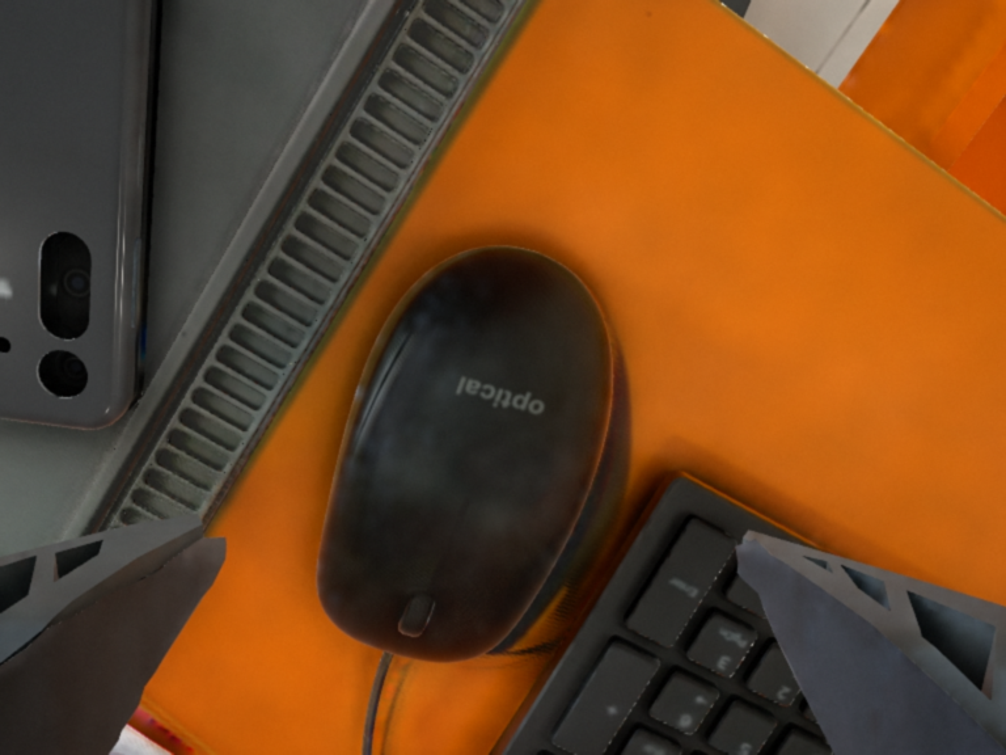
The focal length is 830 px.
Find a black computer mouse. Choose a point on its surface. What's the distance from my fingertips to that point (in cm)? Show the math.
Where the fingertips would meet: at (478, 552), depth ≈ 12.5 cm
Black computer mouse: at (487, 401), depth ≈ 18.2 cm
Forward = object depth − fingertip depth = 18.2 − 12.5 = 5.7 cm
Right of the fingertips ≈ 0.0 cm
Down from the fingertips ≈ -2.1 cm
Distance = √(forward² + right² + down²) = √(5.7² + 0.0² + (-2.1)²) = 6.1 cm
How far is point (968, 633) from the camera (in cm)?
9.2
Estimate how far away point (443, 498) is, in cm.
18.2
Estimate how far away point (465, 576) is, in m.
0.190
